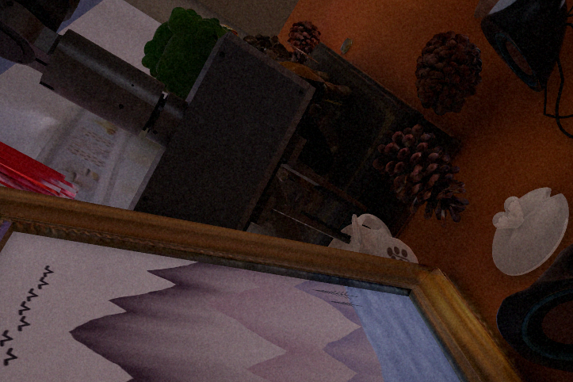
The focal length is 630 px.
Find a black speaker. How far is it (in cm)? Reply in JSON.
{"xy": [570, 317], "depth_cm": 35.0}
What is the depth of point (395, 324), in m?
0.457
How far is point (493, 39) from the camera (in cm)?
58.6
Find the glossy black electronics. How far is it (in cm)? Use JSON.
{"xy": [521, 32], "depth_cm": 52.6}
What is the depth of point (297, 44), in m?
1.297
